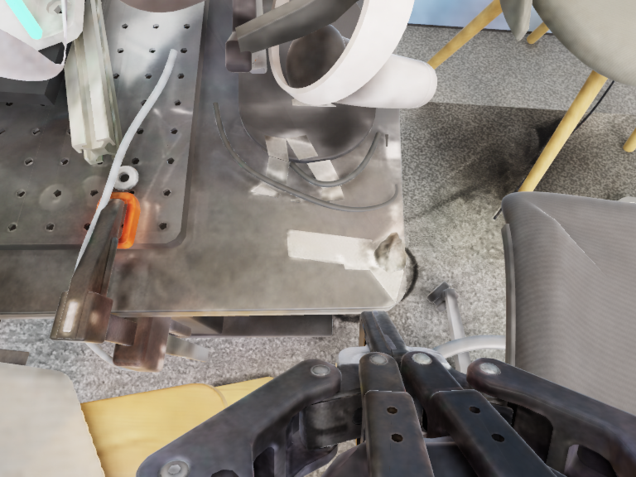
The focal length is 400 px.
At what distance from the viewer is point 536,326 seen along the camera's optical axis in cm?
25.8

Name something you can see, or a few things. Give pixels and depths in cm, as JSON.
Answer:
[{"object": "clamp", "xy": [146, 345], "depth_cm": 30.2}, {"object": "hand controller", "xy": [381, 25], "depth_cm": 18.9}]

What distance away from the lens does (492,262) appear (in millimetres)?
1080

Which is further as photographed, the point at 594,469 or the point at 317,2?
the point at 317,2

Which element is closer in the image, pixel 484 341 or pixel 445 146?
pixel 484 341

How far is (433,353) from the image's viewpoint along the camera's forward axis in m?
0.136

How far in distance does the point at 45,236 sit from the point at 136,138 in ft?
0.300

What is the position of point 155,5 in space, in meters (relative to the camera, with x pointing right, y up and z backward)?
(-0.075, 0.107, -0.185)

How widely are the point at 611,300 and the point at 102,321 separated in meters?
0.331

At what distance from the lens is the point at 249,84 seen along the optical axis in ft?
1.057

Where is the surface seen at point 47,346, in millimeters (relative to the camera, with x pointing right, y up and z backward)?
(-646, -259, -963)

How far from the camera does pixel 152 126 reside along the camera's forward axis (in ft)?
0.992

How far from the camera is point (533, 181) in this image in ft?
3.440

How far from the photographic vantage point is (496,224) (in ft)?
3.664

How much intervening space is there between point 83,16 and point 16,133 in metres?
0.099

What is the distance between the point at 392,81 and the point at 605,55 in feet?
2.285

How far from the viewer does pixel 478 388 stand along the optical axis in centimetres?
11.4

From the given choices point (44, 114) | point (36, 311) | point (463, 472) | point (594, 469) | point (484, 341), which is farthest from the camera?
point (484, 341)
